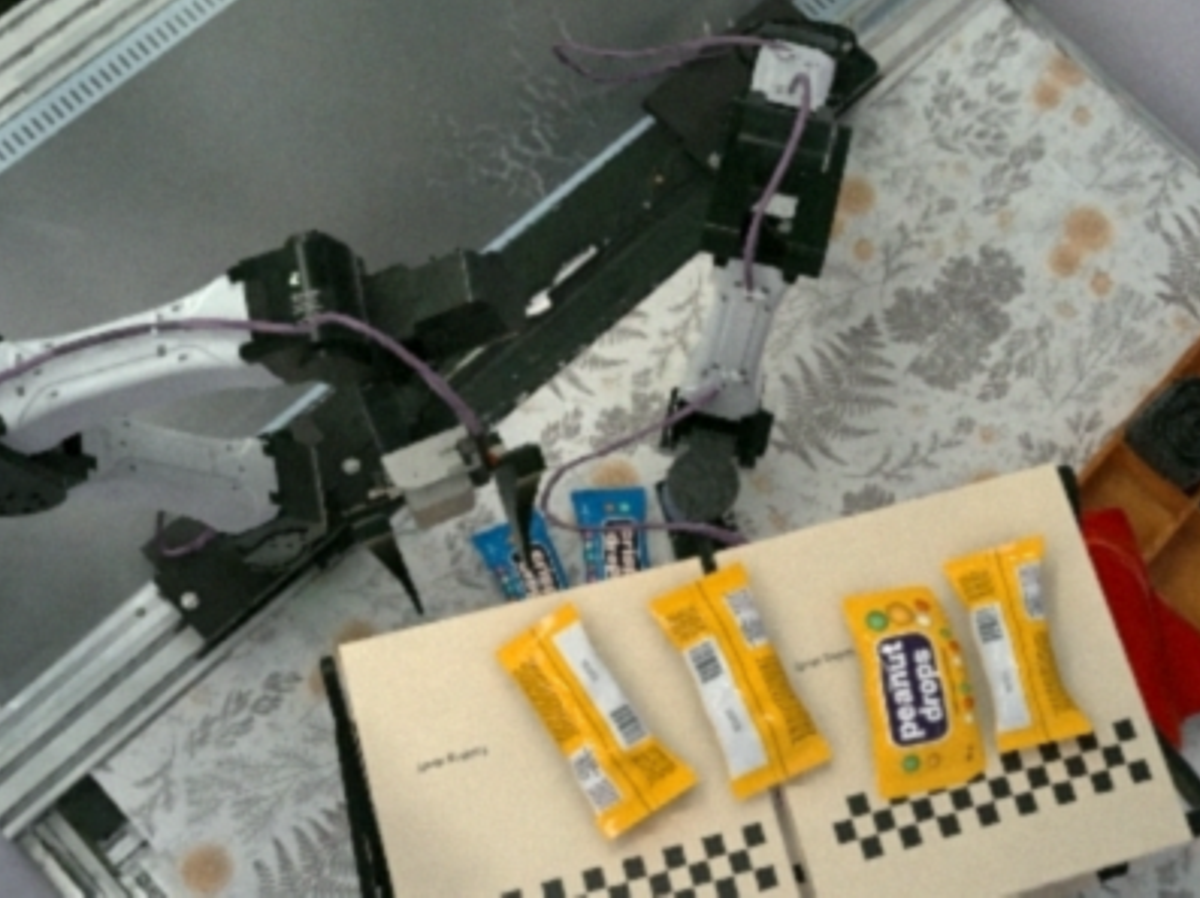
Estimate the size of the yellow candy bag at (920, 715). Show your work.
Physical span ≈ 12.3 cm
Opposite edges: (897, 590), (934, 788)
Span in the image = √((934 − 897)² + (788 − 590)²) = 201 px
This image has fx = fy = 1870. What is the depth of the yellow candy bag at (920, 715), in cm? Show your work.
Distance from the camera = focal length × physical span ÷ span in the image = 1870 × 12.3 ÷ 201 = 114.4 cm
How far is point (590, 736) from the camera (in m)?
1.102
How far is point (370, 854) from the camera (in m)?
1.236
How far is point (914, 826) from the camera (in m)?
1.115
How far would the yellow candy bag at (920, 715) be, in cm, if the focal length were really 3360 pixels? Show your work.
Distance from the camera = focal length × physical span ÷ span in the image = 3360 × 12.3 ÷ 201 = 205.6 cm
